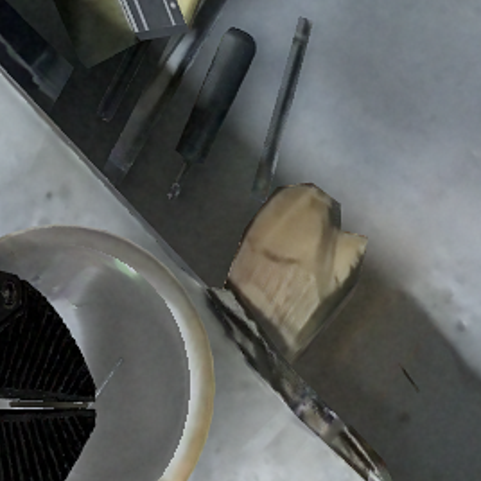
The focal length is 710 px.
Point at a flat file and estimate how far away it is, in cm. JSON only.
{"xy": [277, 137], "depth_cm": 46.4}
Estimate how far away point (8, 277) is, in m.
0.148
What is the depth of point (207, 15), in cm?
47.2
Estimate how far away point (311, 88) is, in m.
0.467
